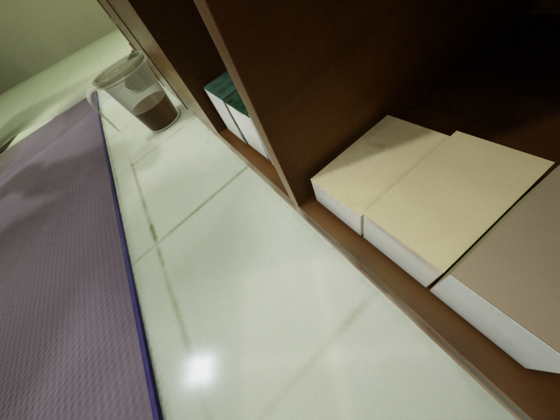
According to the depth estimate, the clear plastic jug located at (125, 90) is 41.6 cm from the camera.
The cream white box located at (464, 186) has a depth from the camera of 13.8 cm.
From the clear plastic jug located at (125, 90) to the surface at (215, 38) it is 44.4 cm.
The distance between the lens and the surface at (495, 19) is 22.9 cm.
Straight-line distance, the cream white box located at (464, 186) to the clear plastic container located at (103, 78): 64.7 cm.
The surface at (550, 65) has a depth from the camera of 21.5 cm.
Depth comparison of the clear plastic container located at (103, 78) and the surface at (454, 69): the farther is the clear plastic container located at (103, 78).
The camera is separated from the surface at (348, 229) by 19.3 cm.
